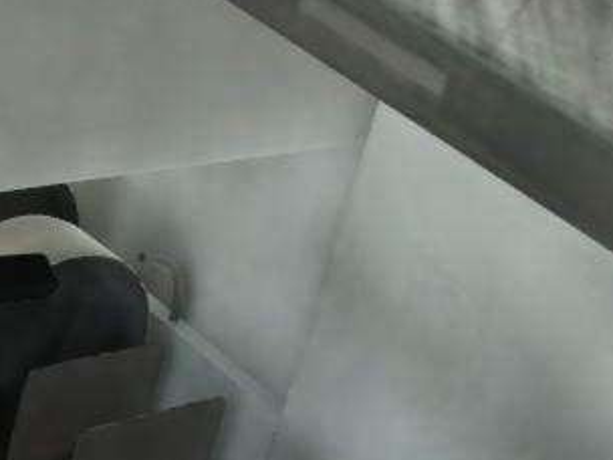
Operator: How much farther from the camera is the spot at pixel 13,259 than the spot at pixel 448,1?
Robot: 0.43 m
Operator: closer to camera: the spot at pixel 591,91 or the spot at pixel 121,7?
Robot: the spot at pixel 591,91
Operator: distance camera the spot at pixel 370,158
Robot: 1.89 m
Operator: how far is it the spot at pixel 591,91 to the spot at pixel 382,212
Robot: 0.81 m
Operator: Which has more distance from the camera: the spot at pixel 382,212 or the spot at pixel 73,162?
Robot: the spot at pixel 382,212
